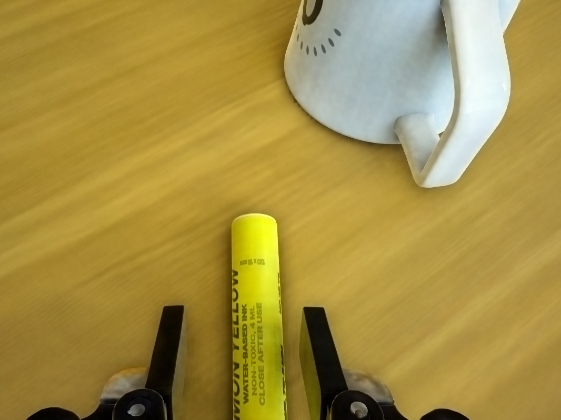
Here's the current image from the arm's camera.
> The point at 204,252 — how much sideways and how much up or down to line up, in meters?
left 0.015 / up 0.008
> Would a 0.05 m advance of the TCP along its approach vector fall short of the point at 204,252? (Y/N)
N
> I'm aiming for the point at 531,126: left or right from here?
right
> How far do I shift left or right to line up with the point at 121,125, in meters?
left 0.057
